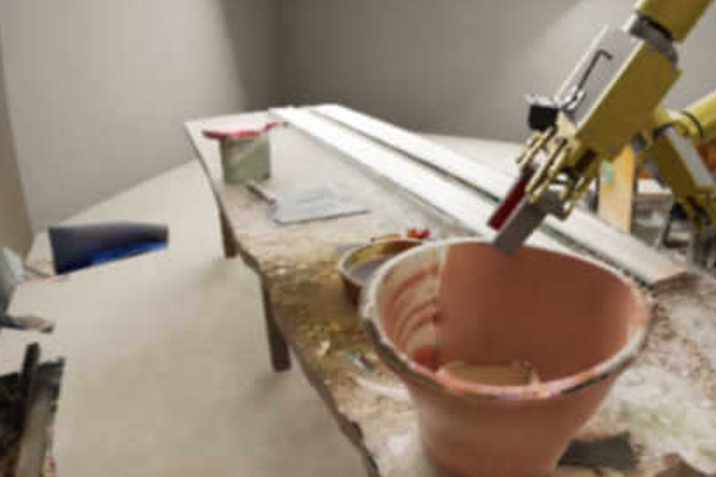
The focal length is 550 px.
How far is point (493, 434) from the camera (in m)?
0.459
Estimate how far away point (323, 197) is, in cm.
131.9
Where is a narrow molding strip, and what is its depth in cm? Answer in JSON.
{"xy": [455, 208], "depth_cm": 119.7}
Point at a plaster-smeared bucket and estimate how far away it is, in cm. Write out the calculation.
Pixel: (445, 315)
Endpoints: (416, 431), (557, 249)
Size in pixels = √((557 - 416)² + (431 - 249)²) = 230 px
True size ≈ 25.0 cm
Depth = focal length × true size / size in pixels = 550 × 25.0 / 230 = 59.8 cm
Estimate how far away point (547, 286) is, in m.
0.607
